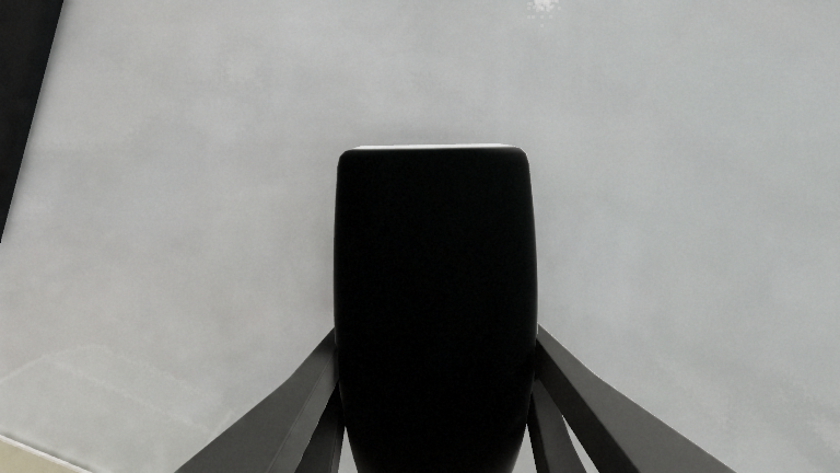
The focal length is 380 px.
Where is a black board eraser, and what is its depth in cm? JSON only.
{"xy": [422, 215], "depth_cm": 8.9}
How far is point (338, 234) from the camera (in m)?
0.095
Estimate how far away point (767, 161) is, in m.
0.162
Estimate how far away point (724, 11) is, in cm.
14.7
